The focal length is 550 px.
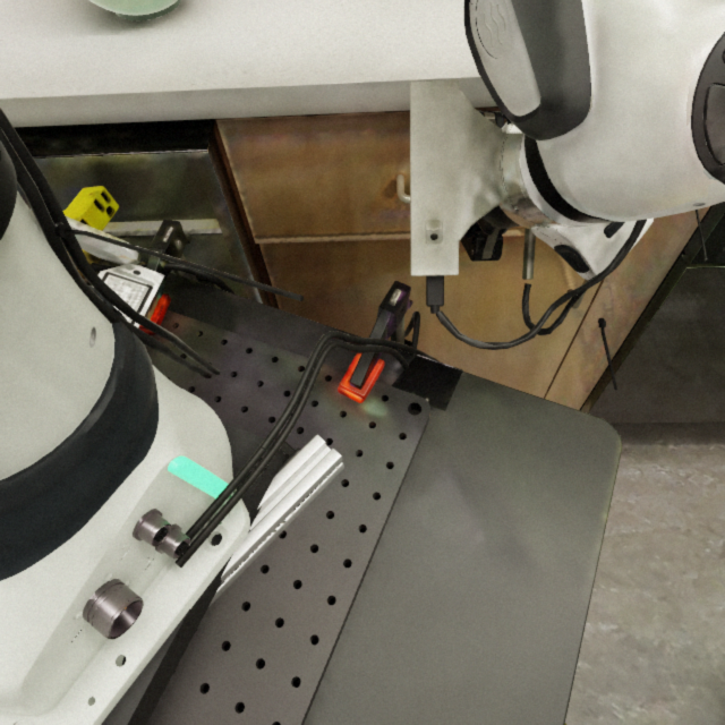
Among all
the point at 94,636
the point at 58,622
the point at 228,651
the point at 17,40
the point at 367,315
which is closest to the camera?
the point at 58,622

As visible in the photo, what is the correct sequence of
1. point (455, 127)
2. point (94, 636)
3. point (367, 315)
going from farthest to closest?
point (367, 315) > point (455, 127) > point (94, 636)

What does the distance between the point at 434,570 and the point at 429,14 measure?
51.2cm

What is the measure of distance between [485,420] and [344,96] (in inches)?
12.46

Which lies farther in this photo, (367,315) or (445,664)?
(367,315)

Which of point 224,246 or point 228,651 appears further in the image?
point 224,246

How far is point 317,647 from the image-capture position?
0.35 m

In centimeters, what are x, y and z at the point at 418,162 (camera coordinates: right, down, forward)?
(3.9, -14.0, 38.1)

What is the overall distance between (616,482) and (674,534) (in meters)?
0.14

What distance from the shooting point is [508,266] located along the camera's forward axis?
0.72 m

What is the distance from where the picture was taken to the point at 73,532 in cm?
25.0

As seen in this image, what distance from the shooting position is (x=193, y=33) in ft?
1.78

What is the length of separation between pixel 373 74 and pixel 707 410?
0.91 metres

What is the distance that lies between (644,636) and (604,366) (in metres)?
0.52

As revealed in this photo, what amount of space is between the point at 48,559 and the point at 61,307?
0.12 m

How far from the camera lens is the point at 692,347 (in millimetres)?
841

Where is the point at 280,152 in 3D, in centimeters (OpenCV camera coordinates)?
(-8.4, -21.5, 55.8)

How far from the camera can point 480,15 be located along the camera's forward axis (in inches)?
11.13

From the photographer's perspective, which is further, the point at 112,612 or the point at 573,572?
the point at 573,572

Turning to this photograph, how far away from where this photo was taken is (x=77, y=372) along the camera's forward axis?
8.61 inches

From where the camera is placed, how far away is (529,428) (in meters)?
0.43

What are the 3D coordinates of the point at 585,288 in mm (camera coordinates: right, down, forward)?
(155, -52, 381)

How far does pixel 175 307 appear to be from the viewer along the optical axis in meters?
0.52
